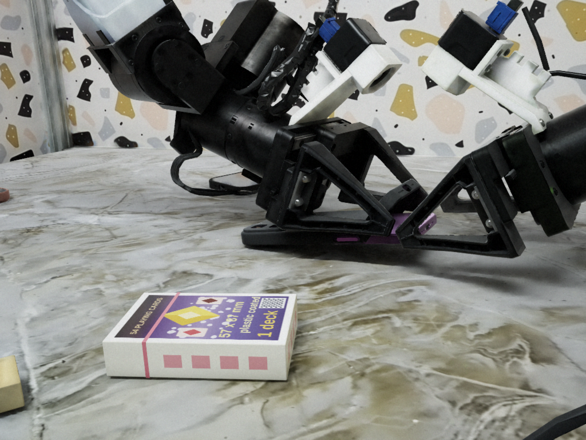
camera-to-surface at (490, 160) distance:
33 cm
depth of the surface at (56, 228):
54 cm
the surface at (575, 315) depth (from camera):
33 cm
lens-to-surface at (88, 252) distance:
47 cm
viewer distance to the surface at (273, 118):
46 cm
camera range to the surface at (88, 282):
41 cm
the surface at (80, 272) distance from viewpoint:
43 cm
